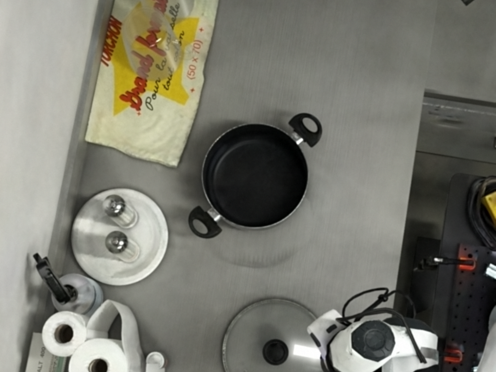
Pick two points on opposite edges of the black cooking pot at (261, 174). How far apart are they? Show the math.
Real size ≈ 25.0 cm
Opposite edges: (204, 161), (306, 189)
Apparent size = √((306 - 204)² + (189 - 161)²) = 106 px
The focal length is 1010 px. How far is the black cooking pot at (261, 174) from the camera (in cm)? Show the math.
Depth = focal length × real size / apparent size = 1010 × 25.0 / 106 = 238.2 cm
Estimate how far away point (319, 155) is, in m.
2.400
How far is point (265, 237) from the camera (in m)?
2.380
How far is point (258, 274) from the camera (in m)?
2.369
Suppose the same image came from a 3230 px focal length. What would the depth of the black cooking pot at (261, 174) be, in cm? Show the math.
Depth = focal length × real size / apparent size = 3230 × 25.0 / 106 = 761.8 cm
